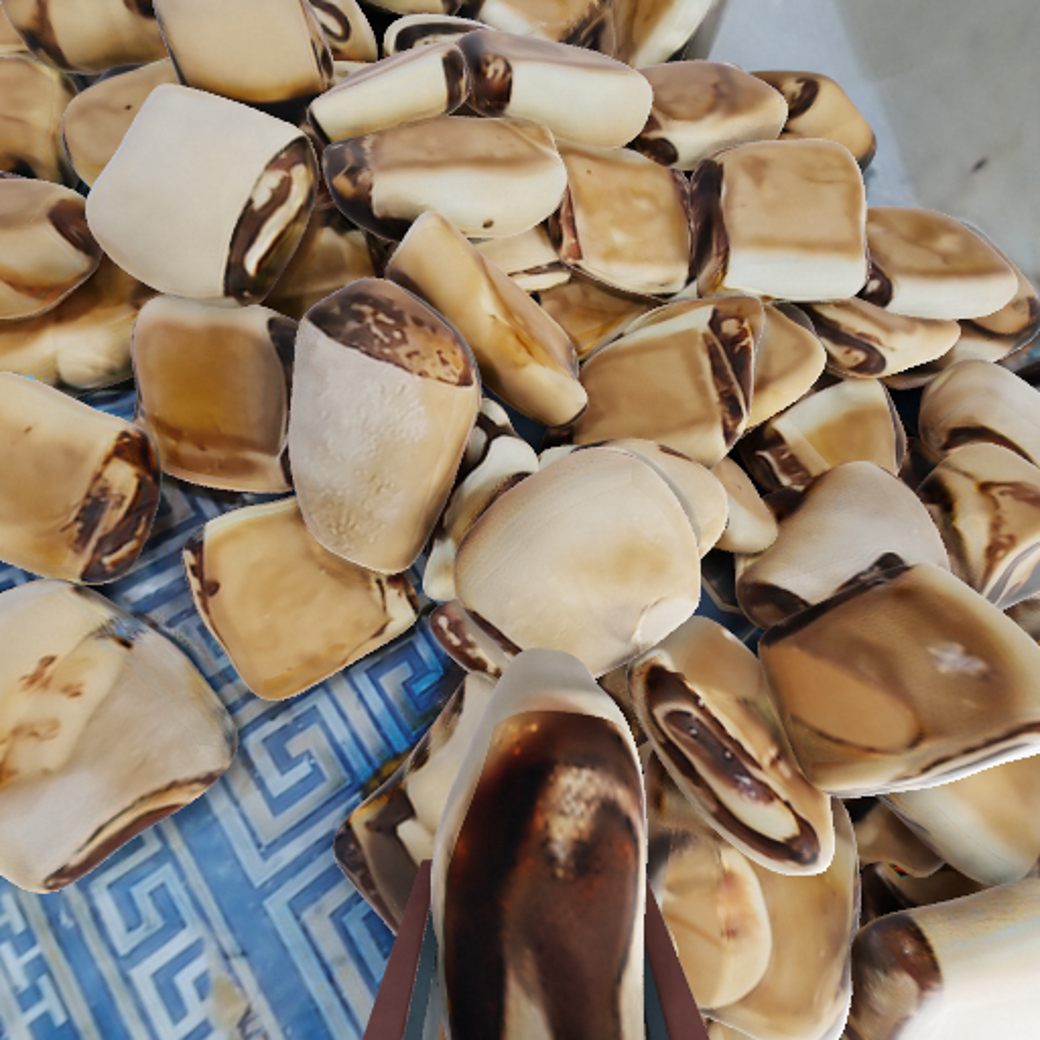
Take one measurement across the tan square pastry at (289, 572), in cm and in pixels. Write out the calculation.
Real size ≈ 11.2 cm
Edge pixels: (249, 505), (345, 667)
Size in pixels = √((345 - 249)² + (667 - 505)²) = 188 px
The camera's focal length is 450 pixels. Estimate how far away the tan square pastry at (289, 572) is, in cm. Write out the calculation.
Depth = focal length × real size / size in pixels = 450 × 11.2 / 188 = 26.8 cm
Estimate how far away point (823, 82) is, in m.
0.329
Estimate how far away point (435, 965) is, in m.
0.089
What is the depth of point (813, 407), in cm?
30.9
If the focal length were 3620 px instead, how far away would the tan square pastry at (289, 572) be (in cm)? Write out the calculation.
Depth = focal length × real size / size in pixels = 3620 × 11.2 / 188 = 215.7 cm
